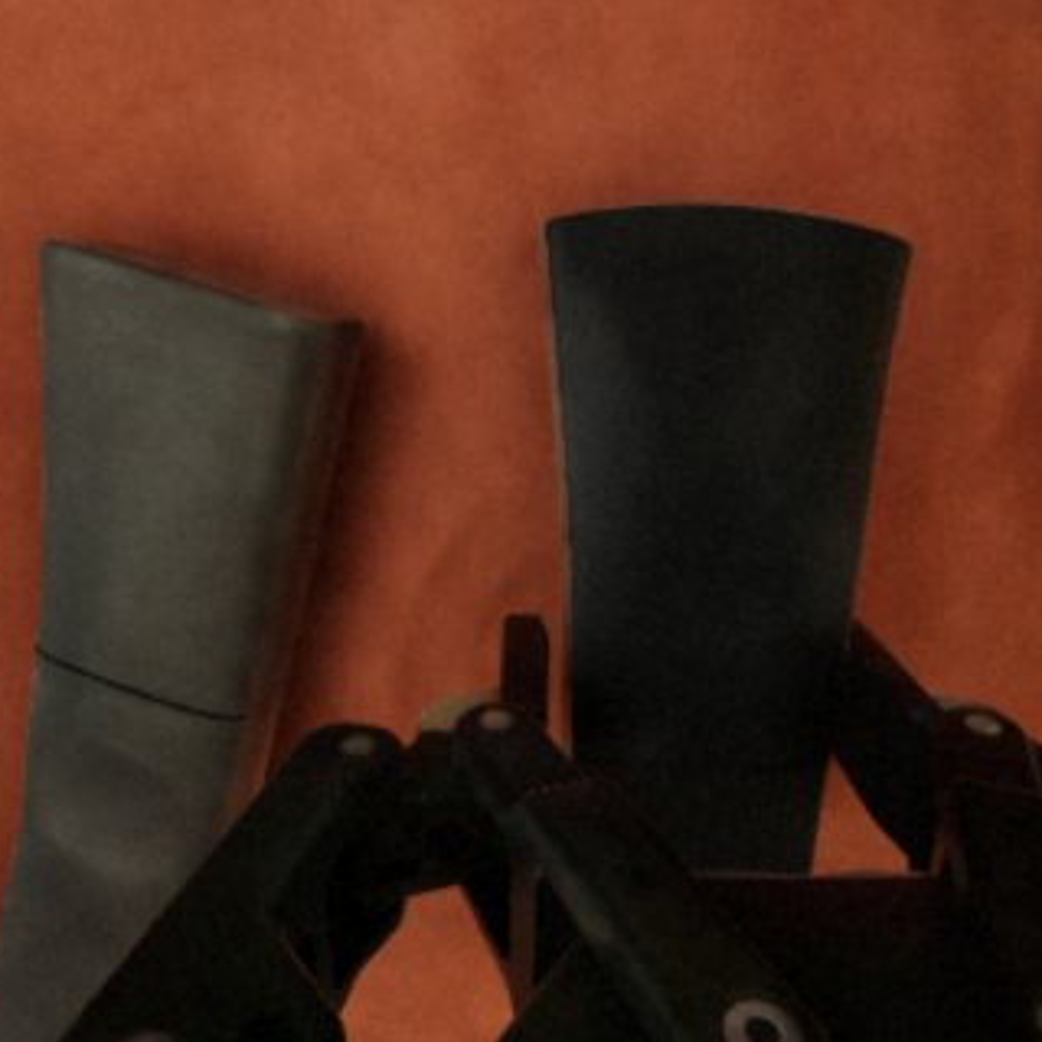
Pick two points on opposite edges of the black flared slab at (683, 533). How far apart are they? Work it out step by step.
Real size ≈ 4.8 cm
Edges: (559, 524), (862, 546)
Size in the image = √((862 − 559)² + (546 − 524)²) = 304 px
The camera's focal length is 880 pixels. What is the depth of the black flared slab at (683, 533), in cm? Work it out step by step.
Distance = focal length × real size / size in the image = 880 × 4.8 / 304 = 13.9 cm
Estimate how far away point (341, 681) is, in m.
0.187
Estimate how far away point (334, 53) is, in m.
0.146
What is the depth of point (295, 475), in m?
0.149
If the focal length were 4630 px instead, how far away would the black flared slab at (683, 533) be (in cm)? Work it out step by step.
Distance = focal length × real size / size in the image = 4630 × 4.8 / 304 = 73.1 cm
